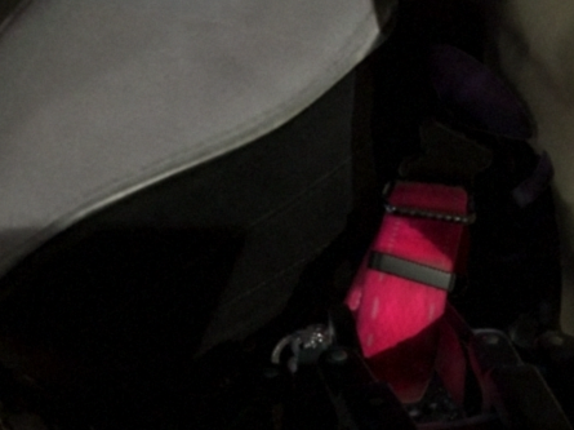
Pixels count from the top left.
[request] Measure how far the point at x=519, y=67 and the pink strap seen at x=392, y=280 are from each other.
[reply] About 96 millimeters
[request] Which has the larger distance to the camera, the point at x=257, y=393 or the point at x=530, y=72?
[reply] The point at x=530, y=72
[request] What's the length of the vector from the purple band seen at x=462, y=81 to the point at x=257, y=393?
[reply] About 127 millimeters
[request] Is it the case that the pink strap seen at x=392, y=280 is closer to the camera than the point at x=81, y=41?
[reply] No
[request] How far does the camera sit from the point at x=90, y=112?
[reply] About 107 millimeters
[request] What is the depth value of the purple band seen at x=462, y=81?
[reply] About 161 millimeters
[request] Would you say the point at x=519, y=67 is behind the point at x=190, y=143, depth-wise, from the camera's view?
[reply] Yes
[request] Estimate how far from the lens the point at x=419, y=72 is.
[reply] About 176 millimeters
